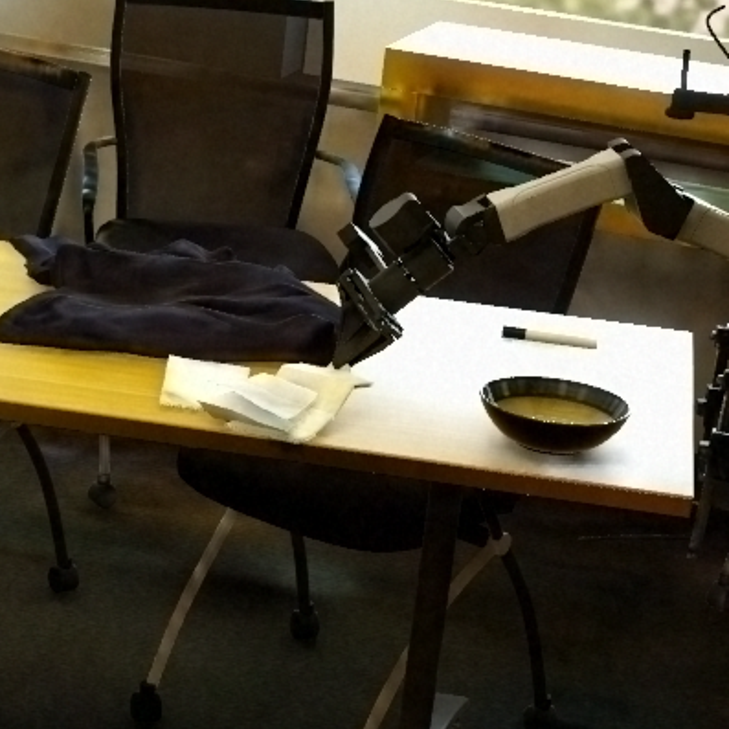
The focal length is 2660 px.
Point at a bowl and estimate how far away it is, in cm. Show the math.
Location: (537, 410)
Edges: (488, 415), (629, 415)
Span in pixels = 629 - 488 = 141 px
True span ~ 18.3 cm
Depth = focal length * true span / span in pixels = 2660 * 18.3 / 141 = 345.2 cm
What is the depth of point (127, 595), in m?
4.83
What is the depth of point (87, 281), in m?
3.92
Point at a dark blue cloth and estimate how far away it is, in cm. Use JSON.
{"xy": [285, 313], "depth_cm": 380.8}
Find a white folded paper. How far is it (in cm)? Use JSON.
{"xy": [313, 375], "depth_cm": 355.5}
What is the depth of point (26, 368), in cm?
364.9
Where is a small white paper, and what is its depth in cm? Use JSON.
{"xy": [274, 395], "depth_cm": 352.2}
